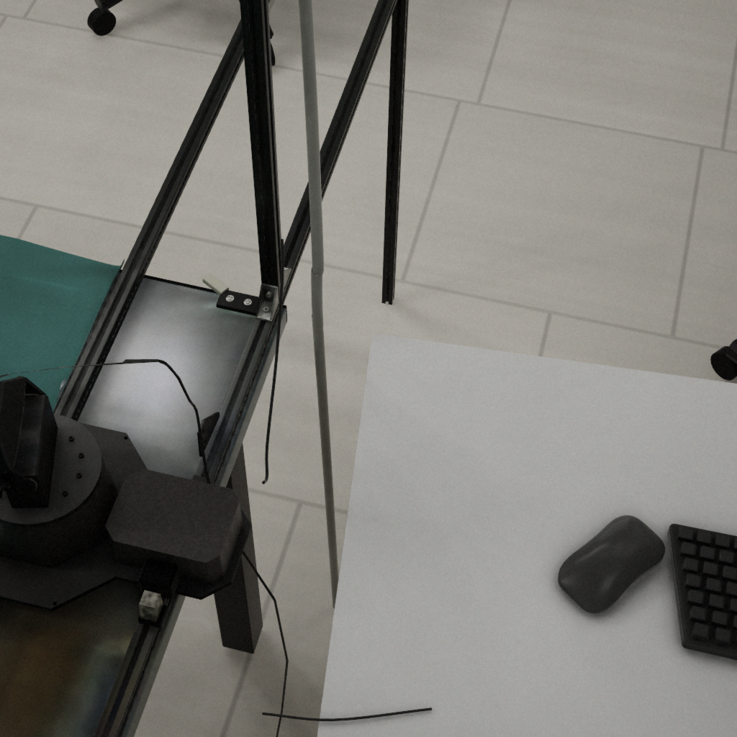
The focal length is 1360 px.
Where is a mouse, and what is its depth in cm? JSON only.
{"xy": [591, 581], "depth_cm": 133.0}
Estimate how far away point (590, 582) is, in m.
1.330
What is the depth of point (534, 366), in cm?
151.2
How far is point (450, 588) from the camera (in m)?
1.350
